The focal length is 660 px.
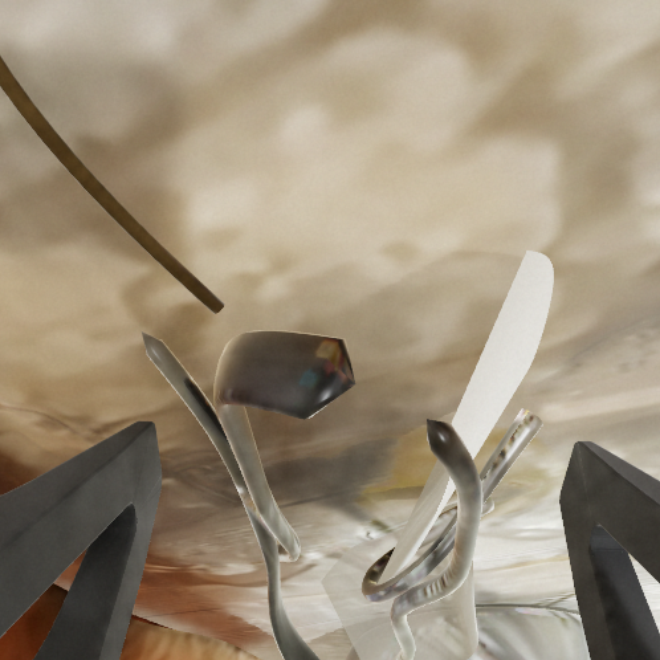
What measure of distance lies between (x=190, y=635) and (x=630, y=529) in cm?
21.4

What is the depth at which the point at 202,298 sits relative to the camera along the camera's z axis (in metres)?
0.08

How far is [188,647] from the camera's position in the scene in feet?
0.84

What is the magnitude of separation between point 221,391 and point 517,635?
23.7 centimetres

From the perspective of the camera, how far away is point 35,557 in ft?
0.24

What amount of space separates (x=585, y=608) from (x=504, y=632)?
192mm

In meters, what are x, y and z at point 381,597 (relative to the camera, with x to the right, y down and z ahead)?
(0.011, 0.057, 0.136)

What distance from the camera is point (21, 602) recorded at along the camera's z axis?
7.0cm

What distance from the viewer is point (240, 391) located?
85 millimetres

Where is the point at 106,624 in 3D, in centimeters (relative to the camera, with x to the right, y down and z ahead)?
(-3.3, 4.3, 9.4)

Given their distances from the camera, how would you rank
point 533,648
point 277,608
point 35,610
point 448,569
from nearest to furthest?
point 448,569 → point 277,608 → point 35,610 → point 533,648

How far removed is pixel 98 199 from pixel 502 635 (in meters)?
0.27

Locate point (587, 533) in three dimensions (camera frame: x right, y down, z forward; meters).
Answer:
(0.042, 0.033, 0.104)

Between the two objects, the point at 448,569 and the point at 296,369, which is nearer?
the point at 296,369

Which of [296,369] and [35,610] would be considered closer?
[296,369]

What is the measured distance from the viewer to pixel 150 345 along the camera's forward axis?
0.14 meters

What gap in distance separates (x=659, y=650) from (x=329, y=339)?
0.07 m

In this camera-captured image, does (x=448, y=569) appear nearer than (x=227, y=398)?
No

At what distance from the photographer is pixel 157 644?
245 mm

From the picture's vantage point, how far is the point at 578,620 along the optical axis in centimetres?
28.1

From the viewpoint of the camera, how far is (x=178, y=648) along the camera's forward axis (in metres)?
0.25

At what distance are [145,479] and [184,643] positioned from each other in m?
0.18

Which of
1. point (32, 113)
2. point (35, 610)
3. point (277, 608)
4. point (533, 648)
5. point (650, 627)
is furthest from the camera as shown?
point (533, 648)
